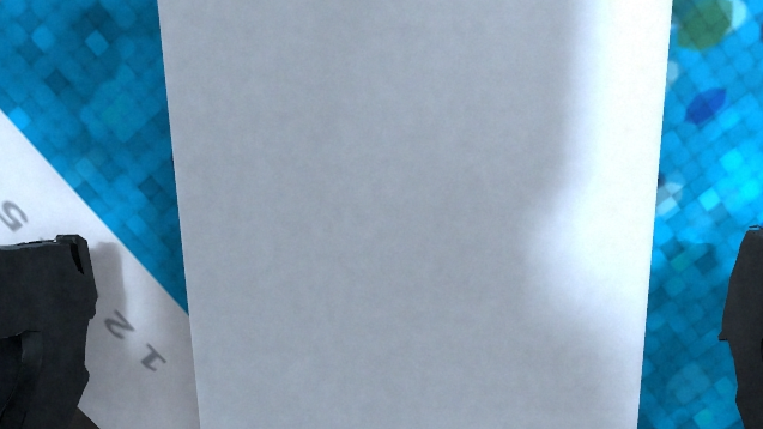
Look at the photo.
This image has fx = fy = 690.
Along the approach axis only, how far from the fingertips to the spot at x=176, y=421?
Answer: 0.3 in
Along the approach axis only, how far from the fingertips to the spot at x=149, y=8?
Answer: 0.7 in
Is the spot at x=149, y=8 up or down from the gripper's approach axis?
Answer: Up
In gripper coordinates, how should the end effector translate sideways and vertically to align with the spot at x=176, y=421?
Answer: 1.4 in left, 1.2 in down
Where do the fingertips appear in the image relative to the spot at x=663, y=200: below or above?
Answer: Below
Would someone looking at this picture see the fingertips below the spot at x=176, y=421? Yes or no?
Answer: No
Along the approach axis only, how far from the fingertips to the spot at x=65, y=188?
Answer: 0.6 in
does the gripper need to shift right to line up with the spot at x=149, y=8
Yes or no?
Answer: No
